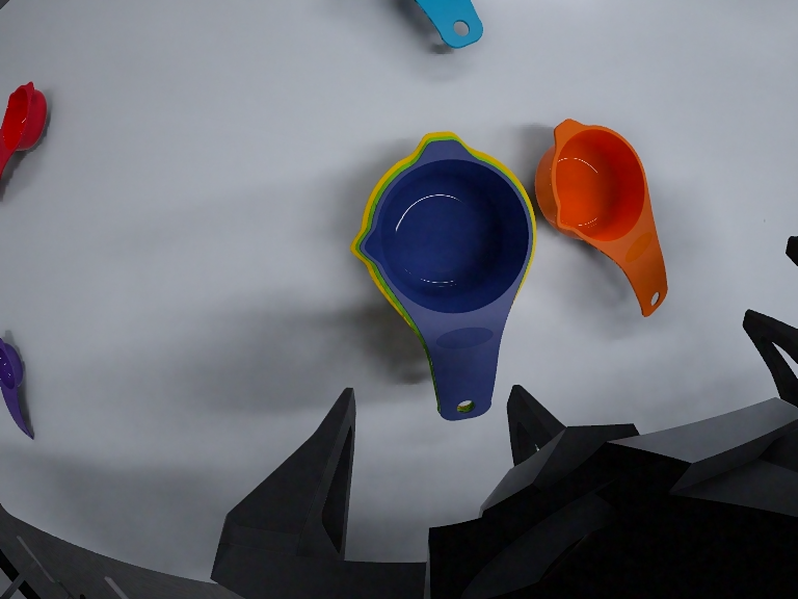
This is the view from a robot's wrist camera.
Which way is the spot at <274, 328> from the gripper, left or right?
Left, no doubt.
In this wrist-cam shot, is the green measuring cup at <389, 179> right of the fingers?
No.
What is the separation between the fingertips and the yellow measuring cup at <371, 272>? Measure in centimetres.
approx 6.3 cm
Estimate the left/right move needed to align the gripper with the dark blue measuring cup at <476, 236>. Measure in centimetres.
Best guess: 3.1 cm to the right.
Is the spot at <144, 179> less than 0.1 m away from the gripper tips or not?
No.
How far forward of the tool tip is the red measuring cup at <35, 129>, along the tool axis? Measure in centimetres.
Roughly 12.2 cm.
